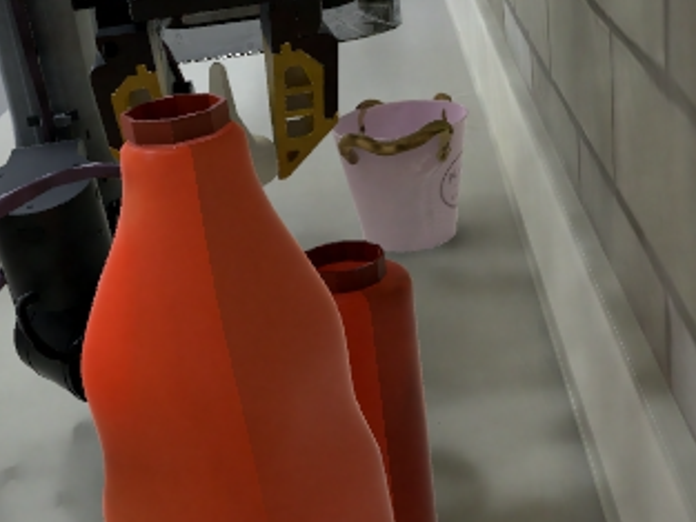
Which one is closer to the lens, the pink bucket near 408,138 or the spot at pixel 619,420, in this image?
A: the pink bucket near 408,138
B: the spot at pixel 619,420
-> B
Checking: how far is the orange plastic jug near 194,263 from my camera right now?
A: 7 inches
B: 13 inches
-> B
Of the spot at pixel 223,29 and the spot at pixel 476,87, which lies nearer to the camera?
A: the spot at pixel 223,29
B: the spot at pixel 476,87
-> B
How far from the camera would you say the spot at pixel 512,189 is?
A: 20 inches
B: 38 inches
C: 128 inches
D: 70 inches
-> B
Is it the spot at pixel 519,72 or the spot at pixel 361,56 that's closer to the camera?
A: the spot at pixel 519,72
B: the spot at pixel 361,56
-> A
Estimate the distance from the camera to the spot at pixel 421,67.
A: 30 inches
B: 192 inches
C: 56 inches
D: 103 inches
-> C
how far is it the pink bucket near 408,138 to the orange plastic jug near 194,263
A: 11 inches
B: 64 inches
C: 35 inches
D: 20 inches
-> D
